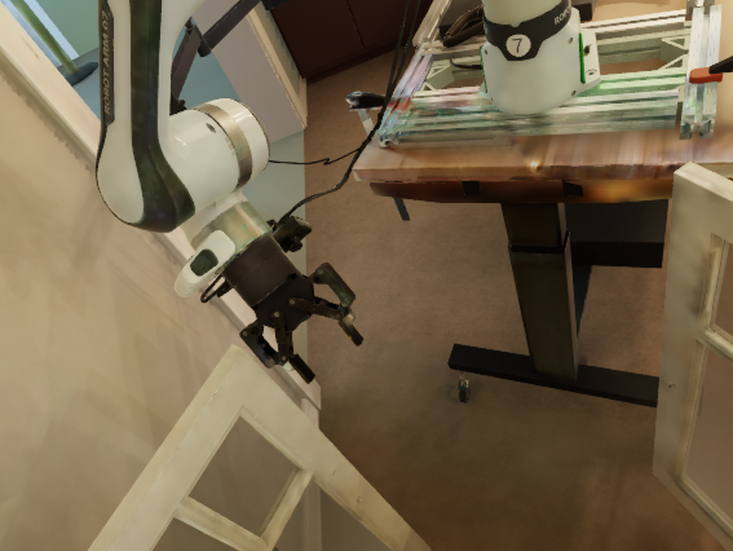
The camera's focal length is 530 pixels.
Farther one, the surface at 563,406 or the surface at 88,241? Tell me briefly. The surface at 563,406 sits farther back.
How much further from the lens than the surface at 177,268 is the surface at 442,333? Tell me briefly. 578 millimetres behind.
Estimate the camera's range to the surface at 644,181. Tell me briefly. That's 756 millimetres.
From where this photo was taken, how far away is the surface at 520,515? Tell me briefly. Depth: 1324 millimetres.
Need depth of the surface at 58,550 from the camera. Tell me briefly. Depth: 692 millimetres.
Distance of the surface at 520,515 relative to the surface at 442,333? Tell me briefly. ~617 millimetres
